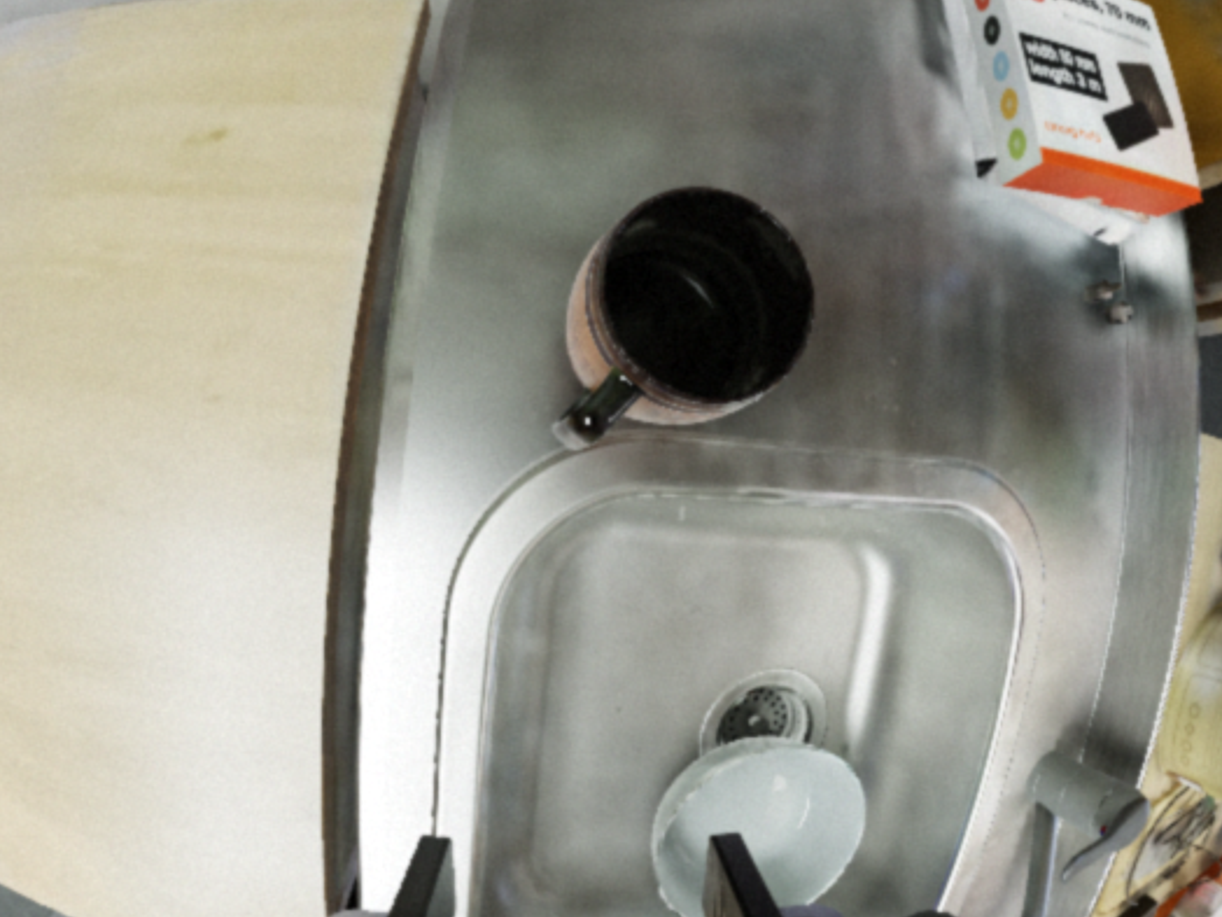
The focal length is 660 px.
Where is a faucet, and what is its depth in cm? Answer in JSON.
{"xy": [1045, 862], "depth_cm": 29.5}
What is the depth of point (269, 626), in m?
0.307
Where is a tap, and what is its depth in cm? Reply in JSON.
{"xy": [1078, 792], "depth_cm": 29.7}
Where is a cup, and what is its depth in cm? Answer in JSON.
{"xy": [686, 264], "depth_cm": 33.1}
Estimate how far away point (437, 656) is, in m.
0.319
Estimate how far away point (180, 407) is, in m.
0.310
